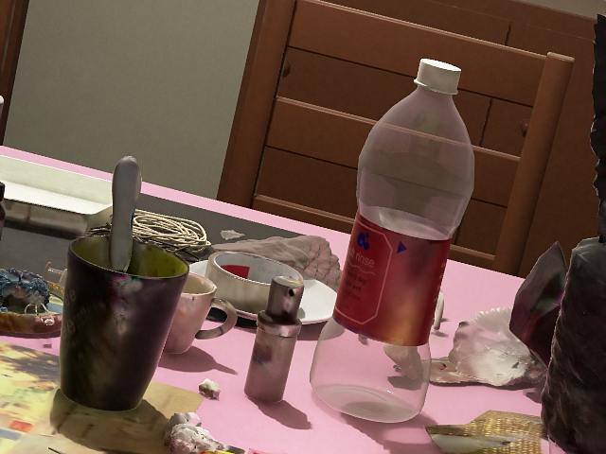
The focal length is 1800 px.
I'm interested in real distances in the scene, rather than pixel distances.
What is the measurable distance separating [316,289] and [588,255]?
1.069 feet

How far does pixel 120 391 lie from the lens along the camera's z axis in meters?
1.28

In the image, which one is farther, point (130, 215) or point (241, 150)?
point (241, 150)

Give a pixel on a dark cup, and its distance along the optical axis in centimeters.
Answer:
(132,328), 125.8 centimeters

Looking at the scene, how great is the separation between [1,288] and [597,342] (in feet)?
1.54

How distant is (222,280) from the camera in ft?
5.12

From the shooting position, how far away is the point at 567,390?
4.634 ft

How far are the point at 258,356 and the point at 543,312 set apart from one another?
0.29 m

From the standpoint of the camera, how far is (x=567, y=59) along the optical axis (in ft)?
7.15

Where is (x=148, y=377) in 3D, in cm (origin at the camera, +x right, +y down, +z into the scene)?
(-11.1, 10.8, 129.0)

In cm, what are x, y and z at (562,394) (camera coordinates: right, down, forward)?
(20.6, 13.3, 142.2)

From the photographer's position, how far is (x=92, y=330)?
1259 mm

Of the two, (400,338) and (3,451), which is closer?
(3,451)

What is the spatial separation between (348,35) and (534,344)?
78.3 cm

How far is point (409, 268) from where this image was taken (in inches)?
53.30

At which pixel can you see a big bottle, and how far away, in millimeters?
(374, 362), 1367 millimeters

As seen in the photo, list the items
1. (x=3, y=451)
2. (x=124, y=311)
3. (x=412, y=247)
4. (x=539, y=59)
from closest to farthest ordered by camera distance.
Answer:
(x=3, y=451) → (x=124, y=311) → (x=412, y=247) → (x=539, y=59)

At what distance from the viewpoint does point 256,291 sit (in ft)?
5.09

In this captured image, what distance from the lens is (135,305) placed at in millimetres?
1252

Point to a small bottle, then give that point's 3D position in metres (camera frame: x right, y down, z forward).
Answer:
(261,383), at (-0.031, 0.119, 1.369)
